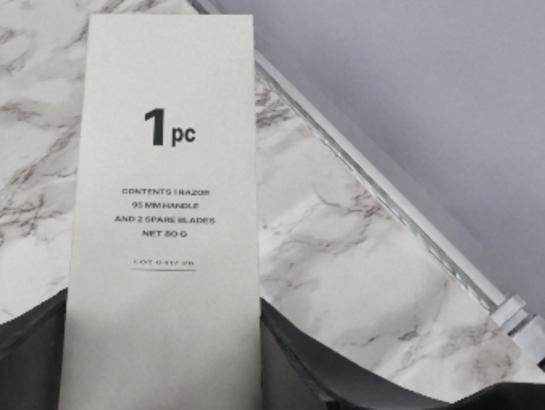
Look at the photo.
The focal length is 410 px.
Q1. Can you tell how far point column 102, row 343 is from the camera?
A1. about 109 mm

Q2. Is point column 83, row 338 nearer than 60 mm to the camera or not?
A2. no

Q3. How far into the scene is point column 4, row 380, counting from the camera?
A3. about 74 mm

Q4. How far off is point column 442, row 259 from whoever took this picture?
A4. about 381 mm

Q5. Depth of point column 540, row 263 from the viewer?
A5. about 374 mm

